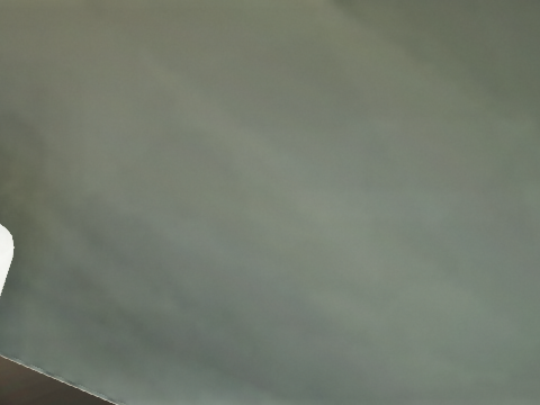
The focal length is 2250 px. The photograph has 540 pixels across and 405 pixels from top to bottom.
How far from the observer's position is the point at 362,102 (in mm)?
494

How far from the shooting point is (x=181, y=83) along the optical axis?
0.52 meters

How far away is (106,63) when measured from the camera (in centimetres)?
52.2

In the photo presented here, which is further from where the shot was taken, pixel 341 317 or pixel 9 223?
pixel 9 223

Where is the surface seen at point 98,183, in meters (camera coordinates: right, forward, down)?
(-0.041, 0.542, -0.004)

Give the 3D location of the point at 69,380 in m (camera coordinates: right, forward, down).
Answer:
(-0.054, 0.606, 0.048)

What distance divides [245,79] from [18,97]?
0.07 metres

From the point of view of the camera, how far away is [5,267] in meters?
0.54

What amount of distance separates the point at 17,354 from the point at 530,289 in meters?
0.16

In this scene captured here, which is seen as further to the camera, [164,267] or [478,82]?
[164,267]

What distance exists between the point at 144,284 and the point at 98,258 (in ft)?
0.04

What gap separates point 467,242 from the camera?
19.66 inches

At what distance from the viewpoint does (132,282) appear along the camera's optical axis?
0.56m

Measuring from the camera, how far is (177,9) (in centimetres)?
50.5

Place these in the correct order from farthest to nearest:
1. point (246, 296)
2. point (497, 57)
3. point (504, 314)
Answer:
point (246, 296), point (504, 314), point (497, 57)

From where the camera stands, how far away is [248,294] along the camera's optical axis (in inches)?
21.22

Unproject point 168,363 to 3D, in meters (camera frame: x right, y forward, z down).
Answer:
(-0.026, 0.568, 0.041)

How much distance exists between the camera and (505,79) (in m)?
0.47

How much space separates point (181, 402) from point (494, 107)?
139mm

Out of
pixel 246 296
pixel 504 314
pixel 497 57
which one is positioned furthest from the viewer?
pixel 246 296

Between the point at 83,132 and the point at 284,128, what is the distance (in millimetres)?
55

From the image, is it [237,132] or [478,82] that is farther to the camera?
[237,132]

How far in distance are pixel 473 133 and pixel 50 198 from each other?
120mm
